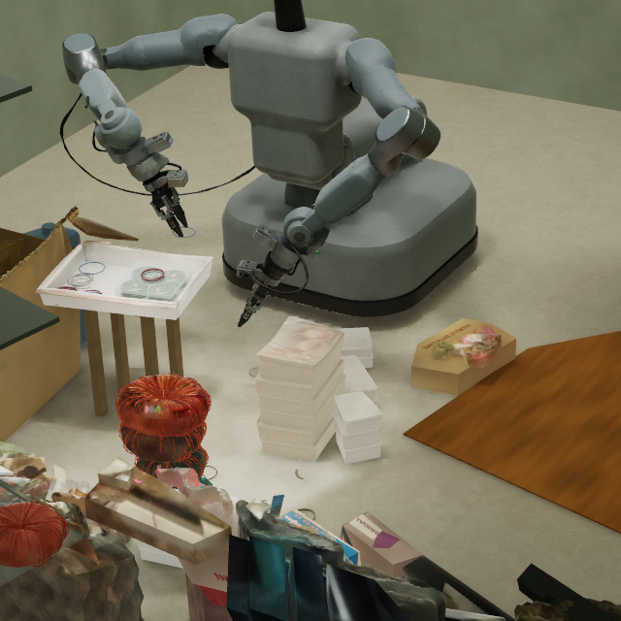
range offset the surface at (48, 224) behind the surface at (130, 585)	1.0 m
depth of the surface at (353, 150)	4.5 m
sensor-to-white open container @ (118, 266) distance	4.2 m
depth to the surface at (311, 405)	4.0 m
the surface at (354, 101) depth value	4.4 m
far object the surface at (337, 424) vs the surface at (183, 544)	the surface at (337, 424)
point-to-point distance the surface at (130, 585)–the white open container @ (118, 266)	1.0 m
